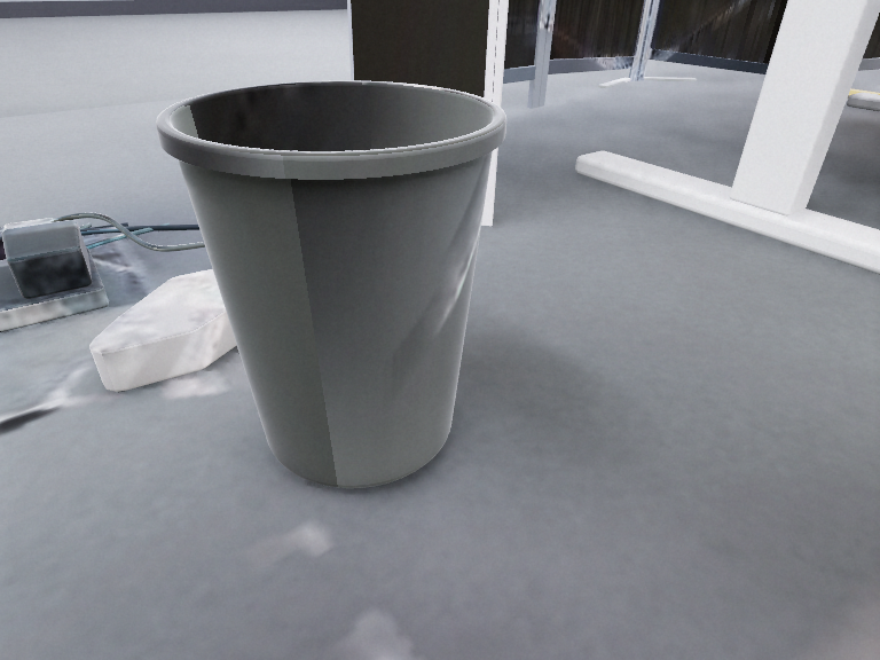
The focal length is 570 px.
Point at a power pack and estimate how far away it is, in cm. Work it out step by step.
Position in the image: (32, 265)
Opposite edges: (9, 265), (86, 250)
Apparent size = √((86 − 9)² + (265 − 250)²) = 78 px
Real size ≈ 7.1 cm
Distance from the camera = focal length × real size / apparent size = 570 × 7.1 / 78 = 51.9 cm
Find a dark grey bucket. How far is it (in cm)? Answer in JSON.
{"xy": [368, 215], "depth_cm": 25.2}
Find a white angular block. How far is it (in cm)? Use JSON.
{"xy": [181, 327], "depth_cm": 45.2}
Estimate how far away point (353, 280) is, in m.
0.27
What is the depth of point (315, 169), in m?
0.23
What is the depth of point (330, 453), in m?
0.34
